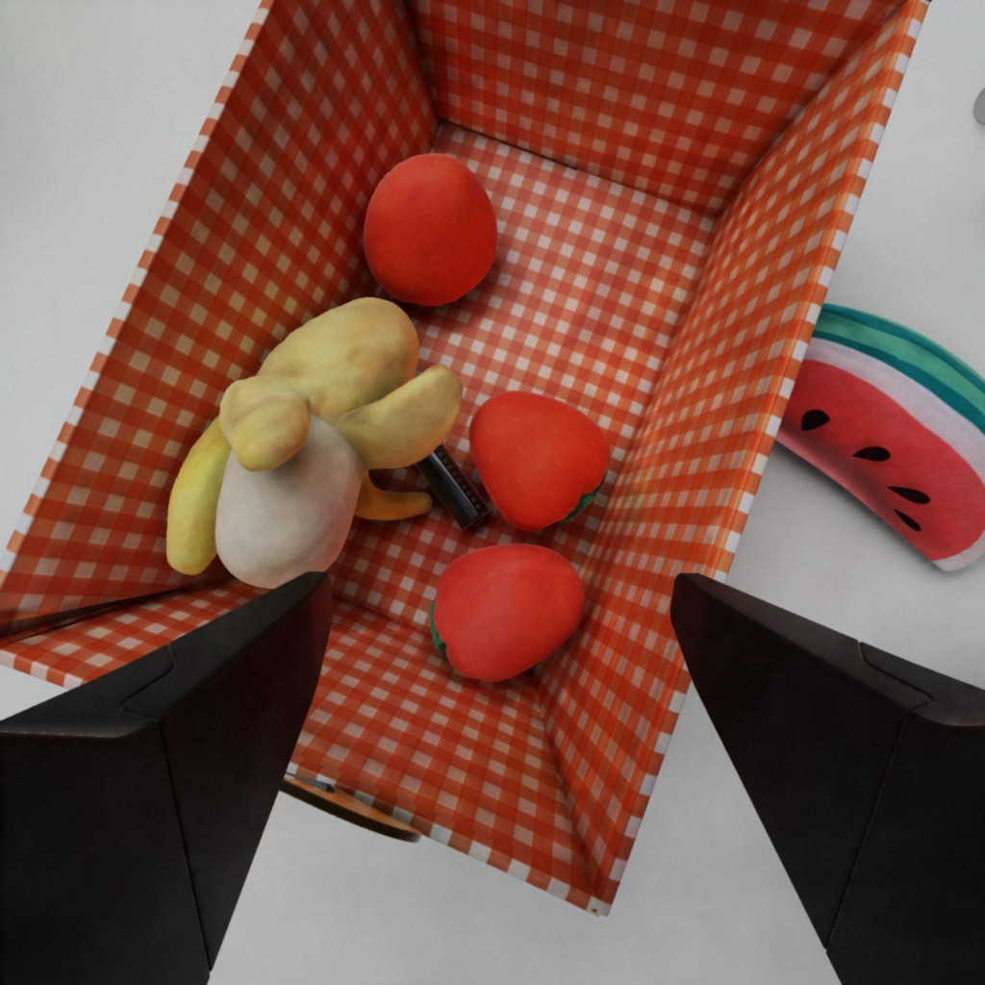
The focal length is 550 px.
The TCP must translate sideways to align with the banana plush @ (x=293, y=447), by 2 inches left.
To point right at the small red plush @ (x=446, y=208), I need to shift 0 inches left and 3 inches up.
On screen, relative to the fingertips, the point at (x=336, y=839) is lower.
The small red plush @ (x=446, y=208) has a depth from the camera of 8 inches.
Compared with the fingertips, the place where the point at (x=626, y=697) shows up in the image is lower.
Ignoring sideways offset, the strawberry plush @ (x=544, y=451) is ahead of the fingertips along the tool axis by 3 inches.
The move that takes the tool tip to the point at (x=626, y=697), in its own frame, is 1 inch right, 2 inches down and 1 inch forward.
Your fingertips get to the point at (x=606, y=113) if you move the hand 2 inches right, 5 inches up and 6 inches forward.
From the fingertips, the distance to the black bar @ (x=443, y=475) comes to 5 inches.
